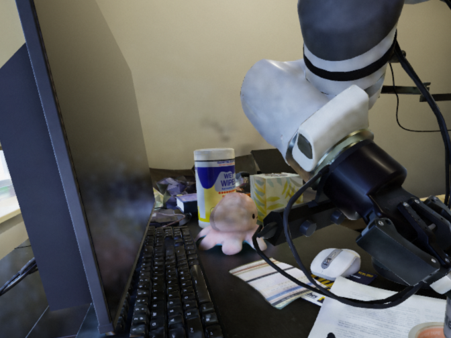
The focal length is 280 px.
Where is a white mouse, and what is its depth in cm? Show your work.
Location: (344, 263)
Opposite edges: (311, 263), (360, 266)
Apparent span = sqrt((360 - 311)^2 + (266 - 263)^2) = 49 px
Actual span: about 8.1 cm
Distance from the camera = focal length * actual span / apparent span = 280 * 8.1 / 49 = 46.3 cm
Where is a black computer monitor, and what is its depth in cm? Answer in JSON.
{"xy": [100, 230], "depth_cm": 20.6}
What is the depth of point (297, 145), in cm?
28.9
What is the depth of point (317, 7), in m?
0.26
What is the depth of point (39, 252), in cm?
19.7
